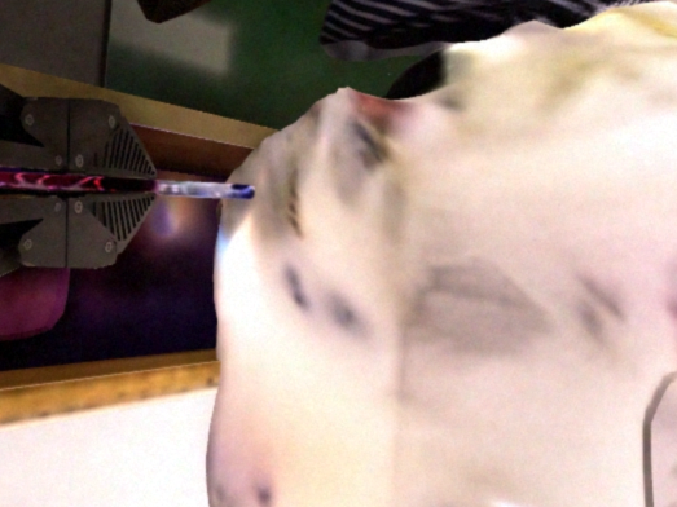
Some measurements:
What depth would a depth sensor at the camera report for pixel (609, 311)?
Answer: In this image, the depth of pixel (609, 311) is roughly 201 millimetres.
When you look at this photo, can you tell me which of the two, pixel (521, 375) or pixel (101, 145), is positioned farther away from the camera that took it?
Answer: Measured from the camera, the farther of pixel (521, 375) and pixel (101, 145) is pixel (521, 375).
Distance of pixel (55, 92) from the lens?
Answer: Measured from the camera, pixel (55, 92) is 166 millimetres away.
Say which is nearer to the lens: pixel (618, 254) or pixel (92, 20).
Answer: In the depth comparison of pixel (618, 254) and pixel (92, 20), the closer one is pixel (618, 254).
What's the depth of pixel (124, 142) in this frame?
Answer: The distance from the camera to pixel (124, 142) is 152 millimetres.
